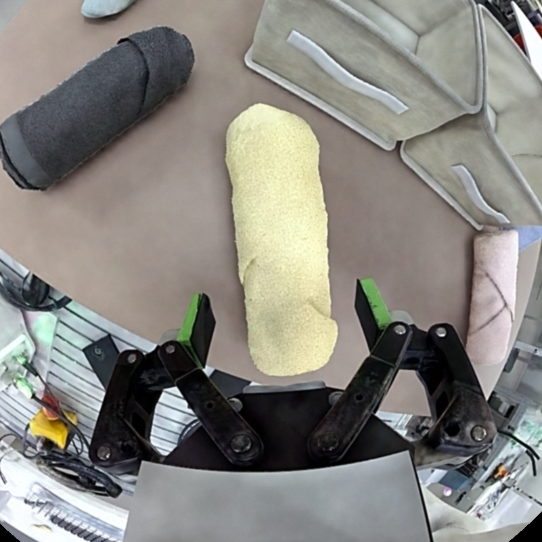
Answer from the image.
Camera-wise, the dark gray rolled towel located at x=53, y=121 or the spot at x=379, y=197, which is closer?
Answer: the dark gray rolled towel located at x=53, y=121
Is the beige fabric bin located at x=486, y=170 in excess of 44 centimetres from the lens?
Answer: no
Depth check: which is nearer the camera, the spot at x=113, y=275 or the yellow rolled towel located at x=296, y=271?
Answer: the yellow rolled towel located at x=296, y=271
